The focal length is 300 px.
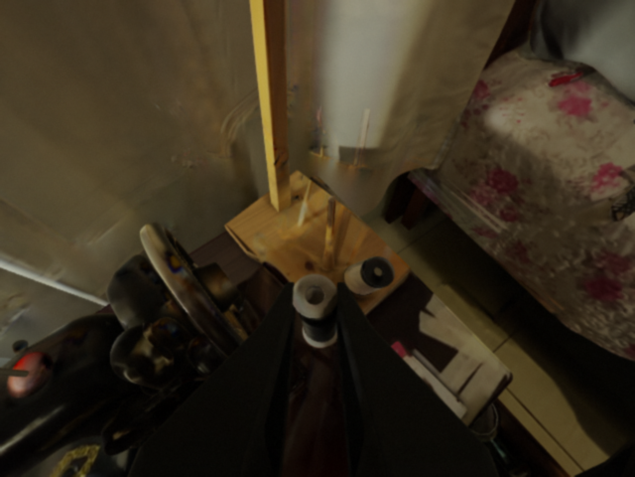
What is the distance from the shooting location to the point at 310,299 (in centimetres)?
12.8

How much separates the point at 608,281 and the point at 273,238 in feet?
2.275

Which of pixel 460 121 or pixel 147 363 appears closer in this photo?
pixel 147 363

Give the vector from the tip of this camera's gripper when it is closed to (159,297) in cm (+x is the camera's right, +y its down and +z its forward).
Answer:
(-10.1, 1.5, 6.6)

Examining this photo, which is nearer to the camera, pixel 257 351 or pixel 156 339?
pixel 257 351

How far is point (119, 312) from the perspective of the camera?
190mm

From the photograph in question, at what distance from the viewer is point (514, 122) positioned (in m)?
0.645

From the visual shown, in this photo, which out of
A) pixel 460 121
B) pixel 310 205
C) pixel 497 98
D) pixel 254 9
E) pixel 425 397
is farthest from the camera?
pixel 460 121

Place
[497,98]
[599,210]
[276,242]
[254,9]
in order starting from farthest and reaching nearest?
[497,98] > [599,210] > [276,242] > [254,9]

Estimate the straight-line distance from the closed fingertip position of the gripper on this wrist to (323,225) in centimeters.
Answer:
32.3

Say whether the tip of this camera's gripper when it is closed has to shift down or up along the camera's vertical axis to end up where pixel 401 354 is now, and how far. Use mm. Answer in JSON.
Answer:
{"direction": "down", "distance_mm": 119}

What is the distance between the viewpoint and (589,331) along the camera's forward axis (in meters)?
0.717

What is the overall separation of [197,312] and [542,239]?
31.29 inches

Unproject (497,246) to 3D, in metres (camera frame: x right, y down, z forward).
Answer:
(0.501, 0.023, 0.827)

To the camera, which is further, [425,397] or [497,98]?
[497,98]

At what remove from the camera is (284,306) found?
0.101 m

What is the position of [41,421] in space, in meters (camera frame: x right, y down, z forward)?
(-0.169, 0.112, 0.182)

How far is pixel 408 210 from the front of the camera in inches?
48.18

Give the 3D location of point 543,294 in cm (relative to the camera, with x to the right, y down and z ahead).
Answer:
(58.8, 14.6, 77.5)

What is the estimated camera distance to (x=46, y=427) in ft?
0.604

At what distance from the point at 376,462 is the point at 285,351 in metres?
0.059

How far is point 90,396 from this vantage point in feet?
0.631

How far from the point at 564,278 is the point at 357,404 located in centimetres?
82.3

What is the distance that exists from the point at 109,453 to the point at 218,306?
0.125m

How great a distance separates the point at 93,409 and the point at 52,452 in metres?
0.040

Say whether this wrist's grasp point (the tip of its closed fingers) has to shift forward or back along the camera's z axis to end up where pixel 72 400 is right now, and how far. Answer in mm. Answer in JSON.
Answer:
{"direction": "forward", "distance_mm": 62}

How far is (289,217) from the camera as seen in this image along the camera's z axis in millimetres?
452
